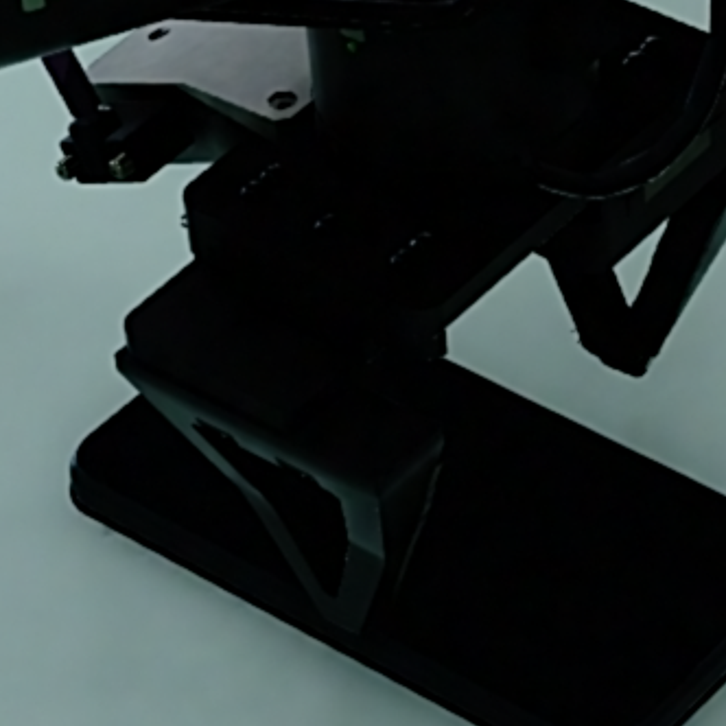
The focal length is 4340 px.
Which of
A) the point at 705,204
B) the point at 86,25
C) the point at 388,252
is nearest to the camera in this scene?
the point at 86,25

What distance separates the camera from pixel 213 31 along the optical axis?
90.2cm

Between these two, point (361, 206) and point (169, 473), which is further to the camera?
point (169, 473)

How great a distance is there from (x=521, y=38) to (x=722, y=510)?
147mm

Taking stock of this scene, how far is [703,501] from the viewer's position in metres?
0.929

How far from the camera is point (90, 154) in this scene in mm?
904

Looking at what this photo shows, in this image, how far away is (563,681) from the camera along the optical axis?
2.919 feet

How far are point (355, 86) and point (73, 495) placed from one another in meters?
0.156

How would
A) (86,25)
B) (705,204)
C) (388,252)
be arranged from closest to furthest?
(86,25) → (388,252) → (705,204)

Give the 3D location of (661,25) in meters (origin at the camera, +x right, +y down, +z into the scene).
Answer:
(0.061, -0.069, 0.887)

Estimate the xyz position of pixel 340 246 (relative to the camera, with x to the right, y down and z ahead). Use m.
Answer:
(-0.004, -0.023, 0.842)

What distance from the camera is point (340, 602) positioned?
0.898 metres

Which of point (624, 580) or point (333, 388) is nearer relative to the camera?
point (333, 388)

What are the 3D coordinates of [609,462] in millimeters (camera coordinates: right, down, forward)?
(53, 22, 940)

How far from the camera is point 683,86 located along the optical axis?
34.28 inches

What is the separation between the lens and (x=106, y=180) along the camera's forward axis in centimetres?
90.6

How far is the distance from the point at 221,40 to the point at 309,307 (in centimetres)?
7.6

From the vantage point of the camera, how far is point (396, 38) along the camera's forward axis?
82.1 cm

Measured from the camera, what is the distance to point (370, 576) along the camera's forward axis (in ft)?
2.889

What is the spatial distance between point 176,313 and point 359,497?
0.056 metres

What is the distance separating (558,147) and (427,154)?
27 mm

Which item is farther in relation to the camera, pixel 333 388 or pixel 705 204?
pixel 705 204

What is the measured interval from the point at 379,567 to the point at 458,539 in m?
0.051
